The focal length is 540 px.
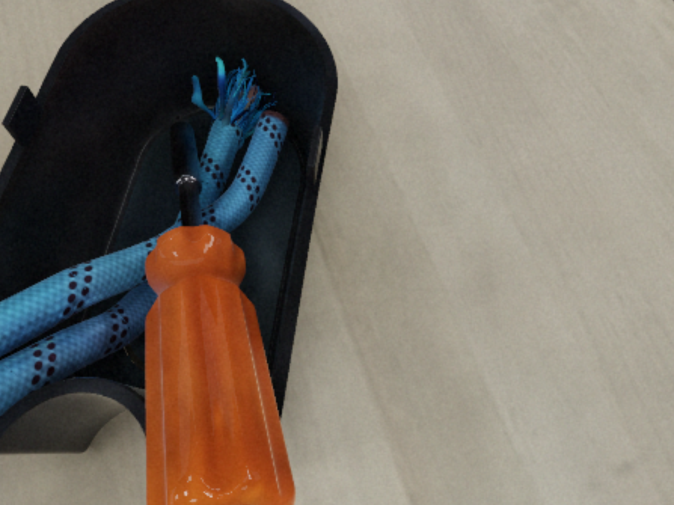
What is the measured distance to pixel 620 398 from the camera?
0.20 meters

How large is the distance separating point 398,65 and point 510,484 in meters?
0.20

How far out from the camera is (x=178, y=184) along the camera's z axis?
197 millimetres

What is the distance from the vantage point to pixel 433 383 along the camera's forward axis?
7.81 inches

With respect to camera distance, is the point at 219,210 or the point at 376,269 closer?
the point at 219,210

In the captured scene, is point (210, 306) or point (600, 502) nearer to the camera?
point (210, 306)

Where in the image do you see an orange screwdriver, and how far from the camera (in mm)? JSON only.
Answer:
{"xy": [231, 431], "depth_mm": 106}

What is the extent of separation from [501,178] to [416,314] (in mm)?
79

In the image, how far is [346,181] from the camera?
0.784ft

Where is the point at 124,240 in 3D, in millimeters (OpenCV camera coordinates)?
(-85, -5, 217)

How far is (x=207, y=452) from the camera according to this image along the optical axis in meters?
0.10

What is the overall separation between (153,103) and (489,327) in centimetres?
16.8

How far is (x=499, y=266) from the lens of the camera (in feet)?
0.73

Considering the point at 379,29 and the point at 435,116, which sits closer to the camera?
the point at 435,116

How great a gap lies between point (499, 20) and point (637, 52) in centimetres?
7.3

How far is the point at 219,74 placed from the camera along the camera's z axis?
0.23 m

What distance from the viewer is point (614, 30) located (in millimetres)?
290

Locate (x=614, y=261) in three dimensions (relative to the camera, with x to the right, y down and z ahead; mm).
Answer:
(118, 4, 225)
